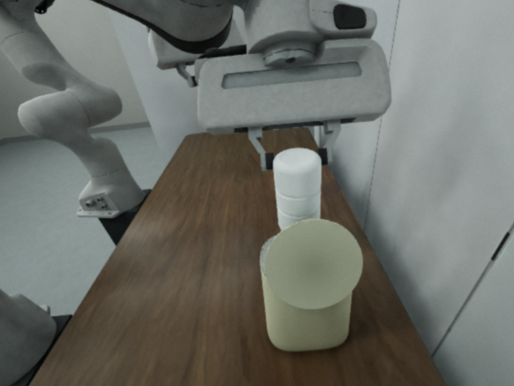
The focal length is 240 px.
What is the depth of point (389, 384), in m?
0.324
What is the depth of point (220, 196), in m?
0.731
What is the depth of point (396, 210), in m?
0.562
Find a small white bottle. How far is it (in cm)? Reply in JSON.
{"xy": [304, 179], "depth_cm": 23.8}
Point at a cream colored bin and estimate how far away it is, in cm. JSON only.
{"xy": [314, 312], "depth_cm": 29.2}
